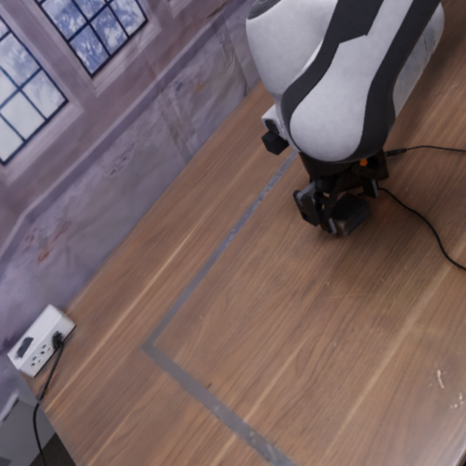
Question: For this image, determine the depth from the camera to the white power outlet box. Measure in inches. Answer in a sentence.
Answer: The white power outlet box appears at a camera distance of 32.8 inches.

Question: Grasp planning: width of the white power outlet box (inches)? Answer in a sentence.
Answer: A gripper closing on the white power outlet box needs an opening of about 3.2 inches.

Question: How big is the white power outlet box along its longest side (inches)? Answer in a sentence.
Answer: In real life, the white power outlet box is about 5.6 inches long.

